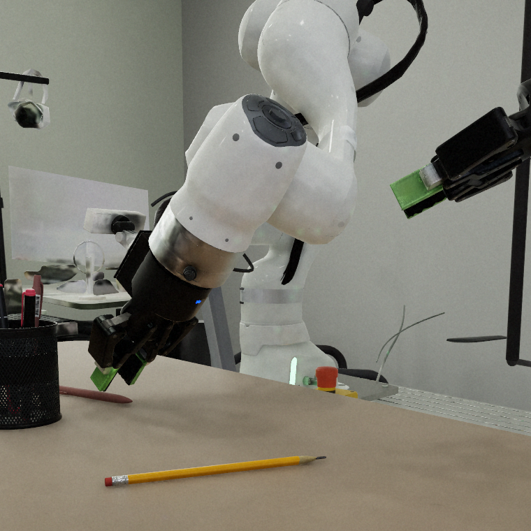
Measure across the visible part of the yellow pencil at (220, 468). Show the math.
Actual size: about 18.3 cm
Edges: (104, 482), (326, 457)
Size in pixels = sqrt((326 - 104)^2 + (482 - 457)^2) = 223 px
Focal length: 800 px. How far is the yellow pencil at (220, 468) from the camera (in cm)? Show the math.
Depth = focal length * actual size / size in pixels = 800 * 18.3 / 223 = 65.7 cm
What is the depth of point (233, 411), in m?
0.862
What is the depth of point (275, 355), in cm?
139.8
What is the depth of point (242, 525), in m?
0.531
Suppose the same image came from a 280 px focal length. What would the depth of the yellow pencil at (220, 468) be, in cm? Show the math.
Depth = focal length * actual size / size in pixels = 280 * 18.3 / 223 = 23.0 cm
